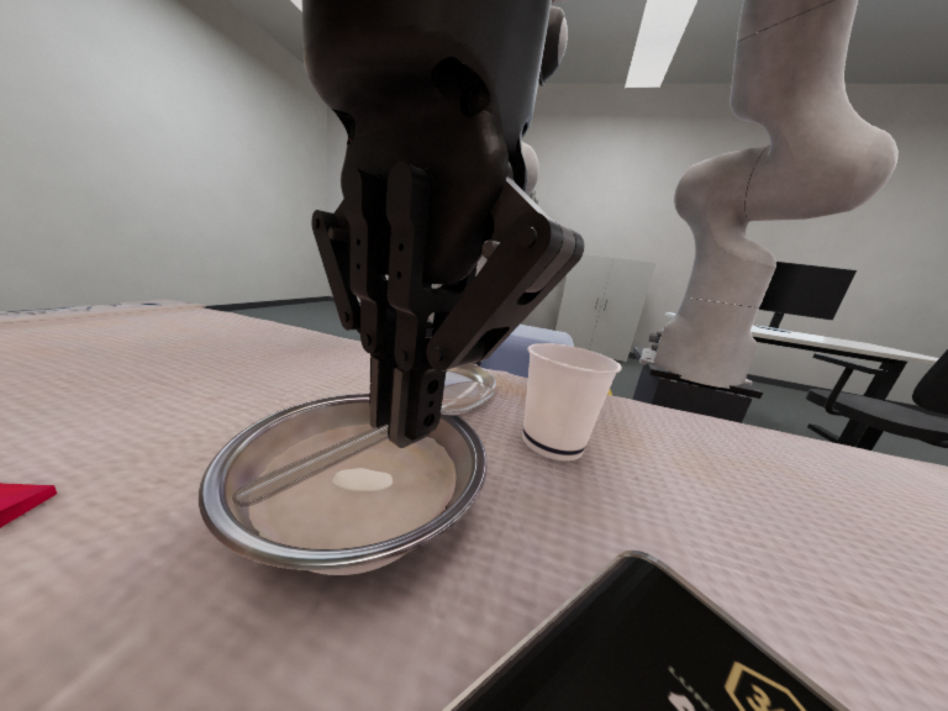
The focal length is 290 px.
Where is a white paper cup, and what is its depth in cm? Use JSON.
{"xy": [553, 412], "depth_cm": 23.8}
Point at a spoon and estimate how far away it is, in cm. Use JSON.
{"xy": [275, 483], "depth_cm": 9.9}
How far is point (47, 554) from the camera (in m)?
0.131
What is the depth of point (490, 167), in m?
0.081
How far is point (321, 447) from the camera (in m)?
0.190
